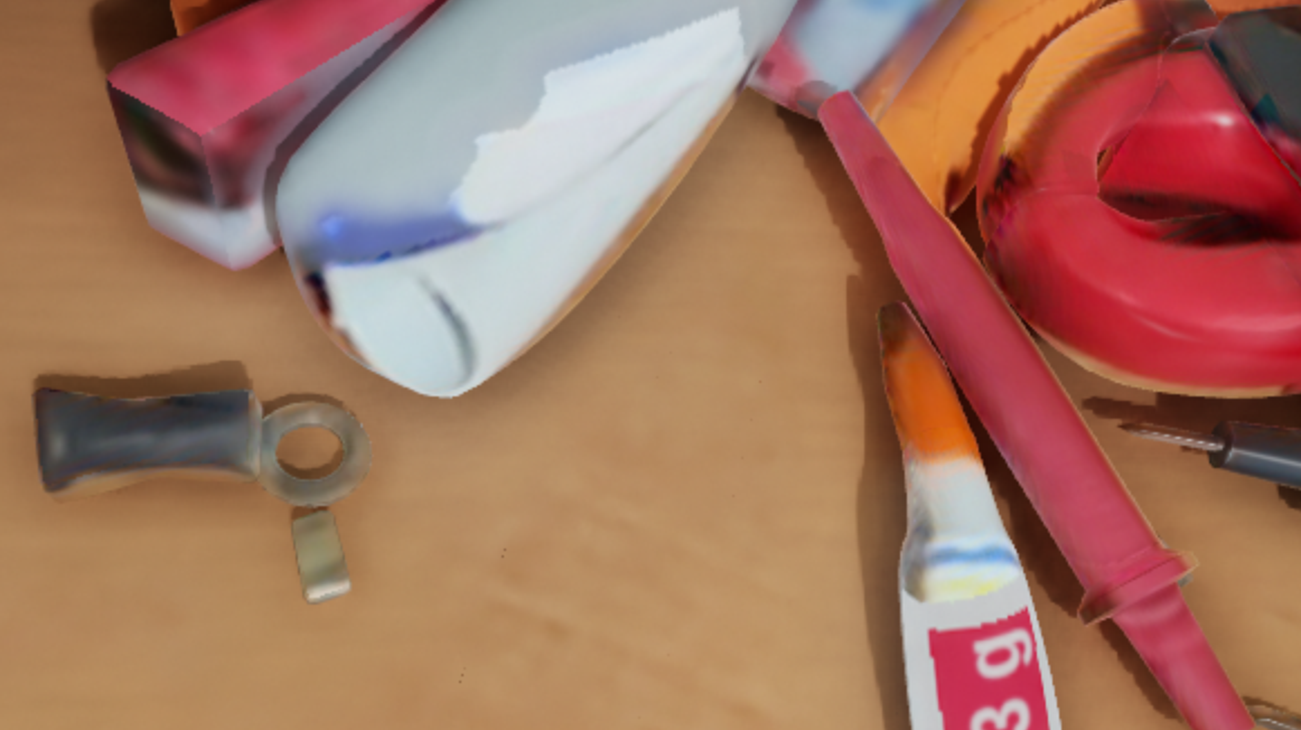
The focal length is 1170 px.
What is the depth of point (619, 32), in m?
0.130
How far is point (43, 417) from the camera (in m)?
0.121
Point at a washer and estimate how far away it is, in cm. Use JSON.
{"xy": [321, 415], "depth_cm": 12.9}
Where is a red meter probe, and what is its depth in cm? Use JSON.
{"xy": [957, 287], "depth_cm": 14.5}
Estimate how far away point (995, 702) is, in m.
0.126
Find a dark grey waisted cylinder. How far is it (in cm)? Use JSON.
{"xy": [86, 442], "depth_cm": 12.0}
